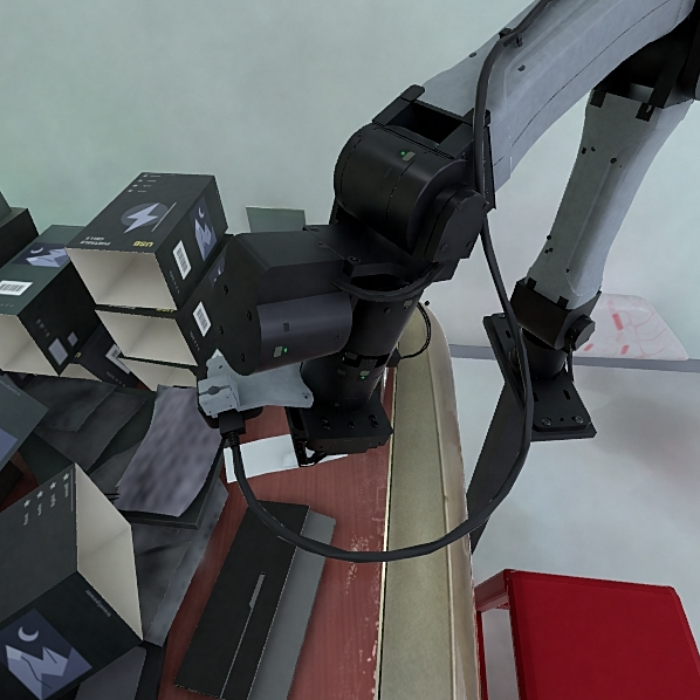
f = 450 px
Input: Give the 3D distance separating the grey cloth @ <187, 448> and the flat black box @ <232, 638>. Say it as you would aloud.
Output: one hundred eighty-one millimetres
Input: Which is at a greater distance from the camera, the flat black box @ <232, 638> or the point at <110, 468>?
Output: the point at <110, 468>
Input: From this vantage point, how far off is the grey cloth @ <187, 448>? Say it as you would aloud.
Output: four hundred seventy-eight millimetres
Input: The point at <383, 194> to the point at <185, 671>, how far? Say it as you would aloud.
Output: four hundred seventeen millimetres
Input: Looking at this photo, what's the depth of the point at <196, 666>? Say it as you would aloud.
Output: three hundred ninety millimetres
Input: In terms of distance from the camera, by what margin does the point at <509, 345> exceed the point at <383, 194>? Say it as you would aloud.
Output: three hundred eighty-seven millimetres
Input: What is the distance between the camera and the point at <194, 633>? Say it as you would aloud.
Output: four hundred ten millimetres
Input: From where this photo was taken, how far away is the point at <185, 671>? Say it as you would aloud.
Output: three hundred eighty-nine millimetres
